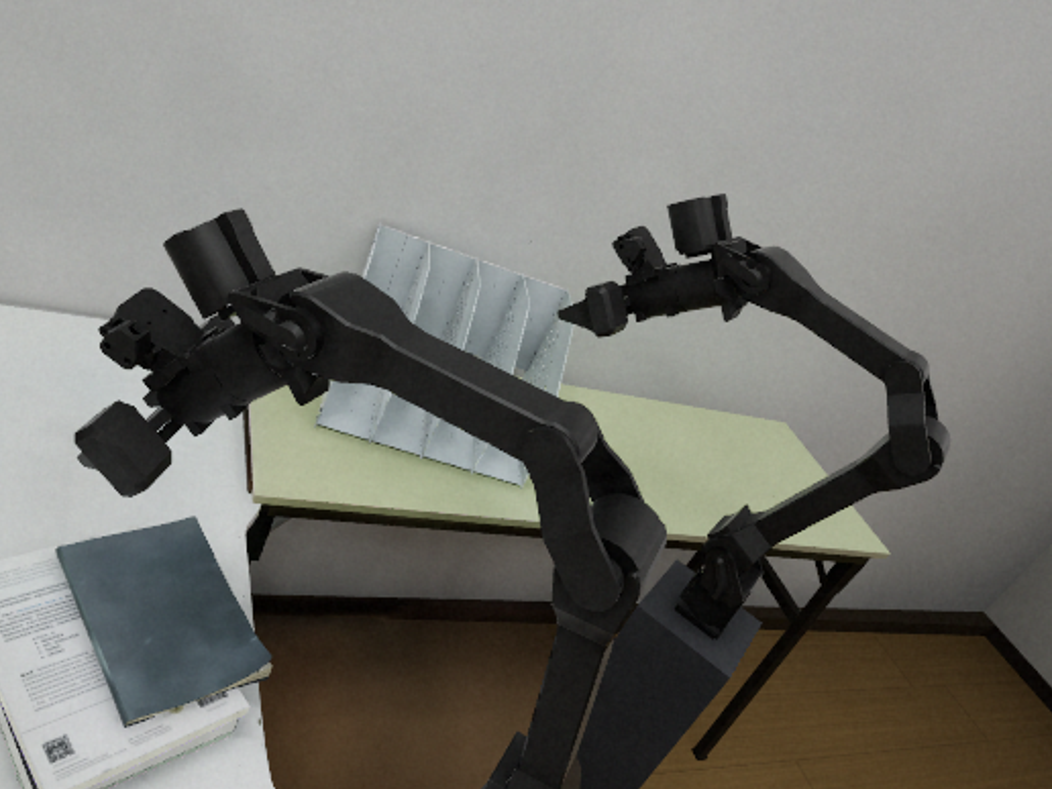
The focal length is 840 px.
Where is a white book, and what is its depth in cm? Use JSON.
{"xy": [54, 665], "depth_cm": 77.3}
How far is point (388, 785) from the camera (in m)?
1.621
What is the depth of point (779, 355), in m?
1.795
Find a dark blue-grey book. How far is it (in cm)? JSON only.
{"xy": [158, 645], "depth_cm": 81.4}
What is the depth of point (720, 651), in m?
1.073
